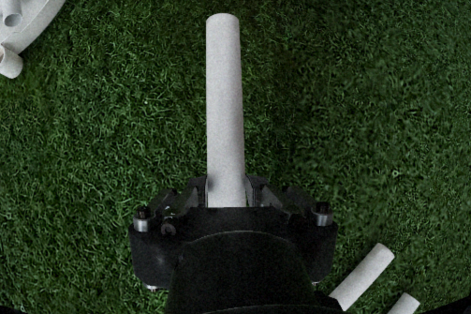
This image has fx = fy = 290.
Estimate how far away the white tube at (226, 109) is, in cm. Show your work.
Physical size ≈ 2.8 cm
Edges: (207, 110), (242, 109)
Apparent size = √((242 - 207)² + (110 - 109)²) = 35 px
Distance = focal length · physical size / apparent size = 290 · 2.8 / 35 = 23.2 cm
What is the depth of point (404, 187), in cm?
33.1
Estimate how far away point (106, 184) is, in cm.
32.8
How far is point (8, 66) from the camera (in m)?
0.316
